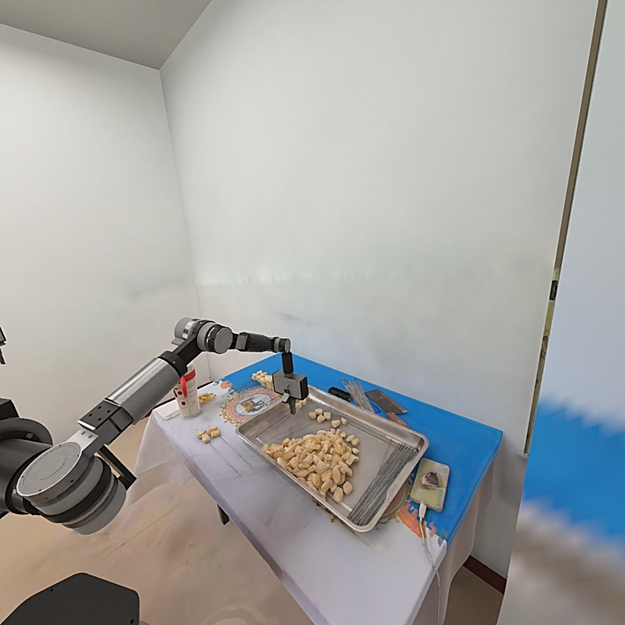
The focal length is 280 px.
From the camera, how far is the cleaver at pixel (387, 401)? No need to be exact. 1.2m
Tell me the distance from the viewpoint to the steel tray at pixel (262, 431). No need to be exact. 1.1m
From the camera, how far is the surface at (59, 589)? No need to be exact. 1.0m
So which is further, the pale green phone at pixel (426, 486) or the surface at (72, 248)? the surface at (72, 248)
